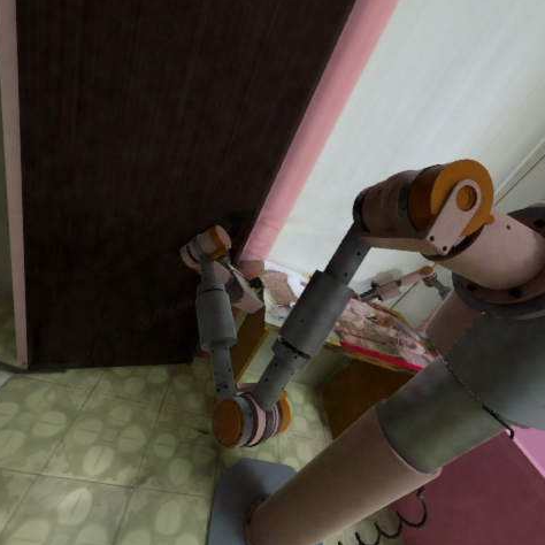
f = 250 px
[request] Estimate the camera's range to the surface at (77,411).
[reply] 102.4 cm
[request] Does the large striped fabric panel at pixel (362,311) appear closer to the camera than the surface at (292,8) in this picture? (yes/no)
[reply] no
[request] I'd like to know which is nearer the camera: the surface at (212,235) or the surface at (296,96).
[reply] the surface at (212,235)
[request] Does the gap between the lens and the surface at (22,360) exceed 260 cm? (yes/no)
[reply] no
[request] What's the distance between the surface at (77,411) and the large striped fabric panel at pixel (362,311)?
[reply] 128.2 cm
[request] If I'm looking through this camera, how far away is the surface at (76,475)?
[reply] 87.8 cm
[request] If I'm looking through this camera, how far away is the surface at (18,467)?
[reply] 83.2 cm
